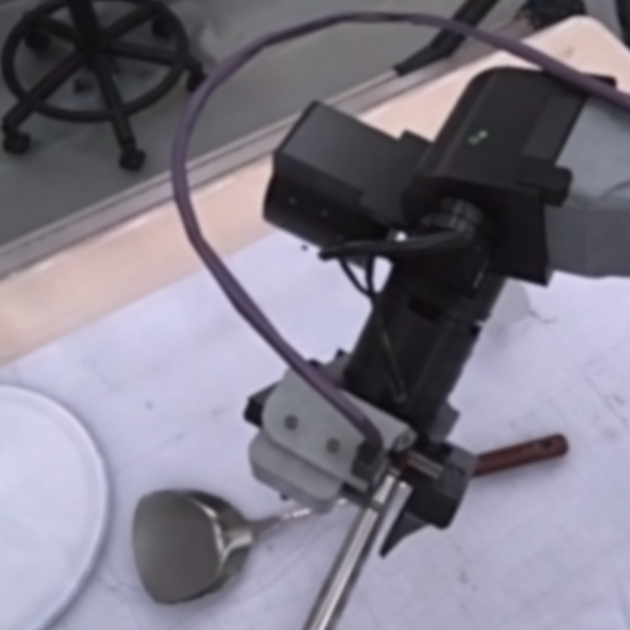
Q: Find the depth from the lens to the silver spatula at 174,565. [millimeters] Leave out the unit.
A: 571
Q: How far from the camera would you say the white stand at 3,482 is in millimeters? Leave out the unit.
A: 615
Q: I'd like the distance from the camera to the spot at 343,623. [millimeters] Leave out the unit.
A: 566
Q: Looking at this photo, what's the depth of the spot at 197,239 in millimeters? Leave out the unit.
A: 306
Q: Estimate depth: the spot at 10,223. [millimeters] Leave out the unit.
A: 1528
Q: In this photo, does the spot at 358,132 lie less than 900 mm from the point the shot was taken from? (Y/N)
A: Y
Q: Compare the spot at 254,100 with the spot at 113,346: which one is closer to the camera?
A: spot at 113,346
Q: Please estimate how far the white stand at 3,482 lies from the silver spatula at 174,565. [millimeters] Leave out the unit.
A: 149
